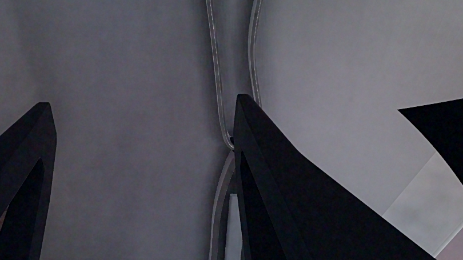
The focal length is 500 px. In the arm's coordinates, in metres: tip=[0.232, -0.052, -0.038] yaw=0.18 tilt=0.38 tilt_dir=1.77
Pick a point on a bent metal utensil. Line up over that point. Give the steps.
Bent metal utensil: at (215, 225)
Spot straight below the gripper: (153, 58)
Gap right in the picture ≈ 0.024 m
Gap up in the picture ≈ -0.065 m
Picture right, in the arm's axes = (cos(yaw), sin(yaw)) = (cos(0.18), sin(0.18)) = (0.984, 0.179)
Picture up, in the arm's axes = (-sin(yaw), cos(yaw)) = (-0.179, 0.984)
Move = gap right × picture right + gap up × picture up = 0.024 × (0.984, 0.179) + (-0.065) × (-0.179, 0.984) = (0.035, -0.060) m
Target = tip + move = (0.232, -0.052) + (0.035, -0.060) = (0.267, -0.112) m
Distance to move = √(0.035² + (-0.060)²) = 0.069 m
Already lined up (within 0.02 m)? 0.069 ≥ 0.02, so no
